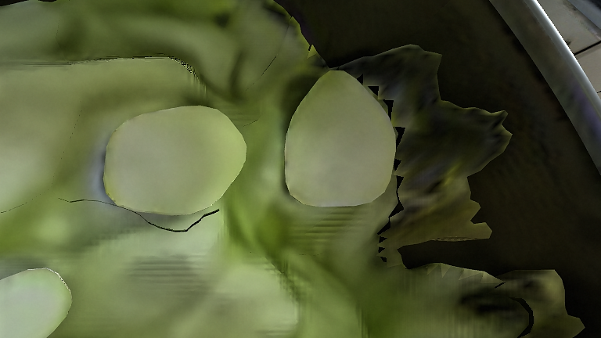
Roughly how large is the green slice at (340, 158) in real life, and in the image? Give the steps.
Actual size ≈ 4.1 cm
Opposite edges: (340, 70), (340, 206)
Size in pixels = 206 - 70 = 136 px
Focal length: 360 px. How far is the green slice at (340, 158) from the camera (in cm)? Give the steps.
Depth = focal length × actual size / size in pixels = 360 × 4.1 / 136 = 10.9 cm
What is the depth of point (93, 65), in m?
0.088
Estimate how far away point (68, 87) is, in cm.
8.5
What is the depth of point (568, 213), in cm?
10.9
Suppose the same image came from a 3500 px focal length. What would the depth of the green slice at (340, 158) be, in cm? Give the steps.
Depth = focal length × actual size / size in pixels = 3500 × 4.1 / 136 = 105.5 cm
